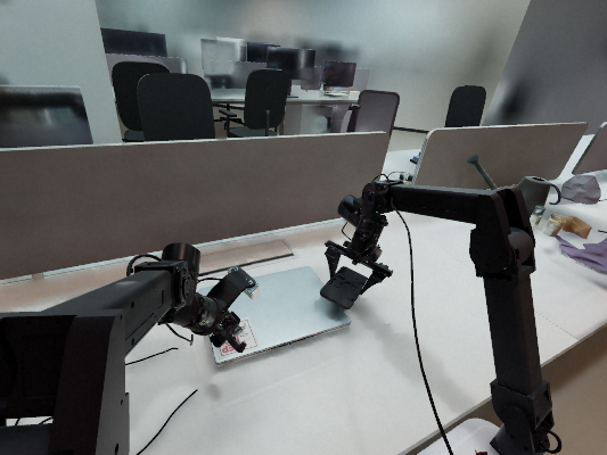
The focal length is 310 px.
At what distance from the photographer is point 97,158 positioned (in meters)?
0.694

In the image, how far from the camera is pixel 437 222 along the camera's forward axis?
1292 millimetres

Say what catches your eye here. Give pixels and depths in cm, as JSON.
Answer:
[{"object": "hatch cover", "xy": [260, 254], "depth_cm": 96.5}, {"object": "black phone", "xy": [344, 289], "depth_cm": 76.1}]

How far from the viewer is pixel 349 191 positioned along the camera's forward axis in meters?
1.139

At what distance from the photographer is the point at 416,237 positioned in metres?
1.168

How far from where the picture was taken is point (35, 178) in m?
0.654

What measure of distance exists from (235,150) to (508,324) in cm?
71.8

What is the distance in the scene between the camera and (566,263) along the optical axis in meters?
1.123

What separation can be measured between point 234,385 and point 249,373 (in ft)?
0.125

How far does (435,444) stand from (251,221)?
2.357 ft

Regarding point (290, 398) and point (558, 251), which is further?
point (558, 251)

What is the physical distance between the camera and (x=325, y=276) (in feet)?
2.978

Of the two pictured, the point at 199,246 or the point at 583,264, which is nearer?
the point at 199,246

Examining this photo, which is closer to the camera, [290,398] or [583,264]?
[290,398]

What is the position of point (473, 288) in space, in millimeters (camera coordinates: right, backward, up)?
(497, -941, -181)

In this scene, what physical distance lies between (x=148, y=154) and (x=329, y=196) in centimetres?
60.1

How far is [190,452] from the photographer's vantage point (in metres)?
0.488

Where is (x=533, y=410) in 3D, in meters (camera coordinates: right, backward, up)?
(0.342, -0.482, -0.274)
